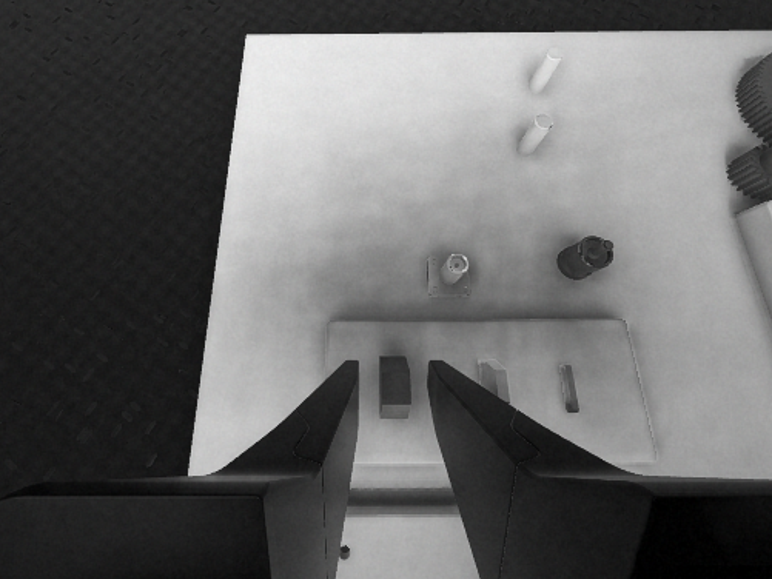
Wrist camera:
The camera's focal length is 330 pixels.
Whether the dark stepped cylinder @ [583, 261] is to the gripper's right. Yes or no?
Yes
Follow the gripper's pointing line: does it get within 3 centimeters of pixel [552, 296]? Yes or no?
No
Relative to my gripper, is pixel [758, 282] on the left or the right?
Right
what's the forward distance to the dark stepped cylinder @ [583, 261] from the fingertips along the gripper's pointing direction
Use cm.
3.1 centimeters
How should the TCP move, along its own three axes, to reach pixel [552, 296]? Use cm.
Right 7.0 centimeters, up 1.4 centimeters, forward 3.8 centimeters
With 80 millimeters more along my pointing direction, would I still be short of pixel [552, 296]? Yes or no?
No
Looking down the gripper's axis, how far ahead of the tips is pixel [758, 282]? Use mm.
40 millimeters
